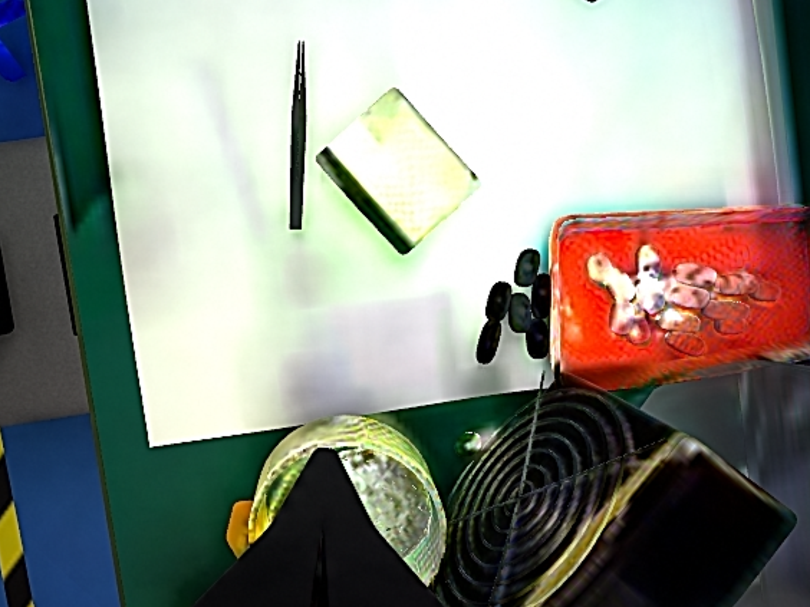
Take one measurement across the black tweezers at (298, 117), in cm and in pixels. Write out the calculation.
Real size ~ 9.2 cm
Edges: (294, 229), (302, 41)
Apparent size = sqrt((302 - 294)**2 + (229 - 41)**2) = 188 px
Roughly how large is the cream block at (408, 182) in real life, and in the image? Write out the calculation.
Real size ~ 6.3 cm
Edges: (353, 122), (442, 220)
Apparent size = sqrt((442 - 353)**2 + (220 - 122)**2) = 132 px
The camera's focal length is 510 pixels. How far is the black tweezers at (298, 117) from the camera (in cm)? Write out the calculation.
Distance = focal length * real size / apparent size = 510 * 9.2 / 188 = 25.0 cm
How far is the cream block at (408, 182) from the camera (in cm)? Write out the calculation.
Distance = focal length * real size / apparent size = 510 * 6.3 / 132 = 24.3 cm
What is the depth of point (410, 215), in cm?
24.5
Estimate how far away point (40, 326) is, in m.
0.833
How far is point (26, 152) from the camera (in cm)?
82.4
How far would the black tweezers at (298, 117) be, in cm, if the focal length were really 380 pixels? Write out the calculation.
Distance = focal length * real size / apparent size = 380 * 9.2 / 188 = 18.6 cm
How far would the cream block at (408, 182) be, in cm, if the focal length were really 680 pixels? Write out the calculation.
Distance = focal length * real size / apparent size = 680 * 6.3 / 132 = 32.5 cm
